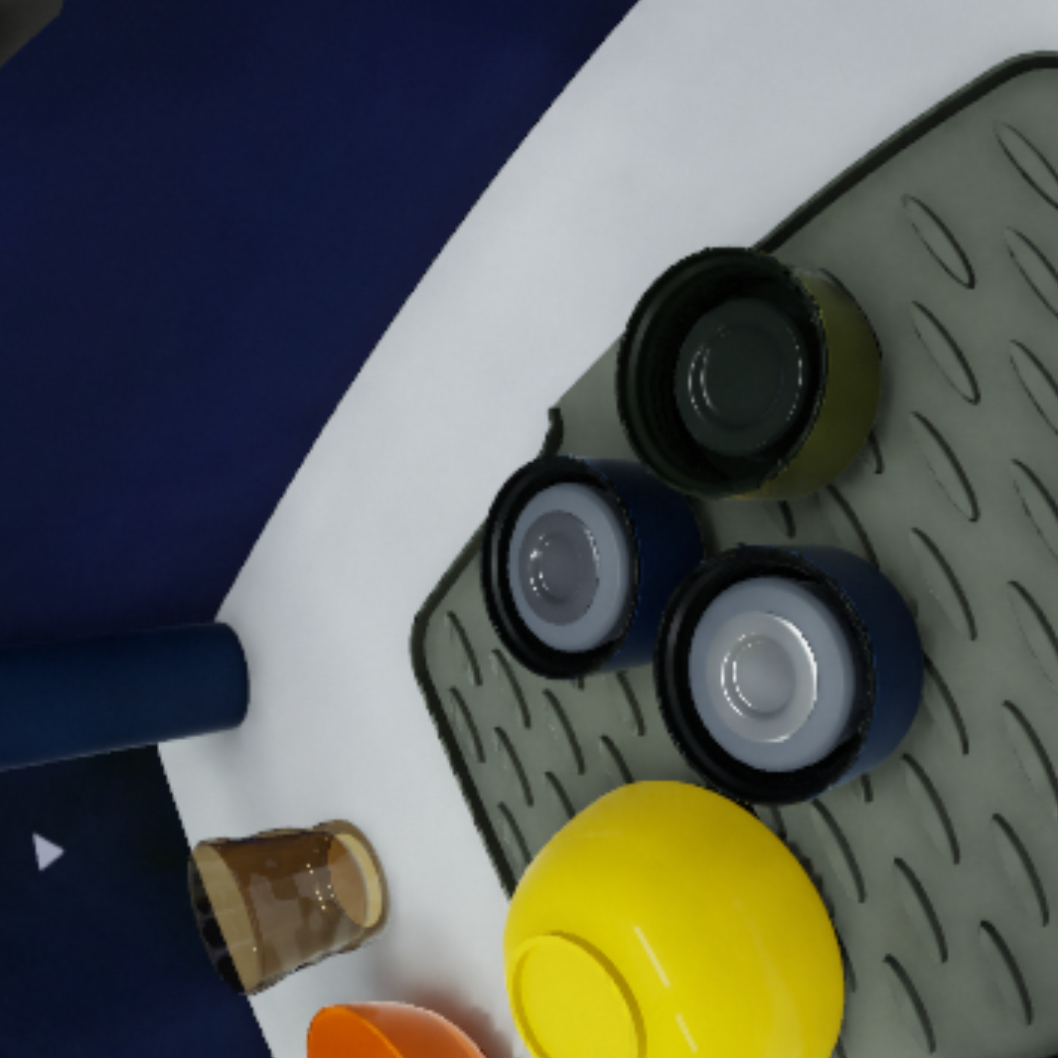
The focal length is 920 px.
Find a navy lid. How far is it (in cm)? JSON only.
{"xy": [824, 680], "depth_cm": 21.3}
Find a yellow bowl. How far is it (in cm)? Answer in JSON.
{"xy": [651, 996], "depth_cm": 23.3}
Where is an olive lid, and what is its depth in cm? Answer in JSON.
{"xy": [728, 359], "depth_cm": 23.0}
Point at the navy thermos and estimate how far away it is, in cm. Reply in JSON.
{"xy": [192, 663], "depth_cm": 45.7}
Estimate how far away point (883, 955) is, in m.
0.25
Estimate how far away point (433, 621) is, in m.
0.36
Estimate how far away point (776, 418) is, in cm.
22.1
